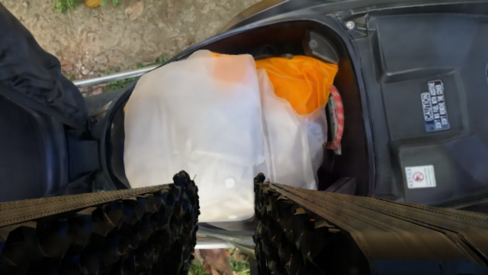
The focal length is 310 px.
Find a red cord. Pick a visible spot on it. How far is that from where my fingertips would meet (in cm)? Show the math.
Where the fingertips would meet: pixel (225, 200), depth ≈ 9.7 cm
Red cord: pixel (334, 117), depth ≈ 49.4 cm
Forward = object depth - fingertip depth = 49.4 - 9.7 = 39.7 cm
Right of the fingertips ≈ 15.2 cm
Down from the fingertips ≈ -5.3 cm
Total distance = √(forward² + right² + down²) = √(39.7² + 15.2² + (-5.3)²) = 42.8 cm
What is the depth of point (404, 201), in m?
0.39
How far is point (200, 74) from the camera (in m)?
0.43
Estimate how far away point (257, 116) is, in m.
0.41
